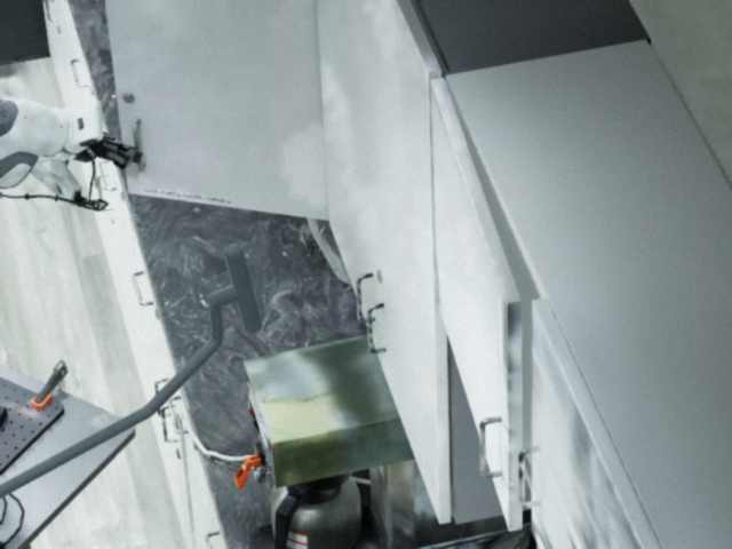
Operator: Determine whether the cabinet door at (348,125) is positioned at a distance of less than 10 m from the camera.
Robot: Yes.
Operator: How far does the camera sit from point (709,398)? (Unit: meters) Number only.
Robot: 3.23
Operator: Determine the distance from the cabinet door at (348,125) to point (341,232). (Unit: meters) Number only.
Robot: 0.34
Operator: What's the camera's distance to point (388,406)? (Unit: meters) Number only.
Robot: 4.57
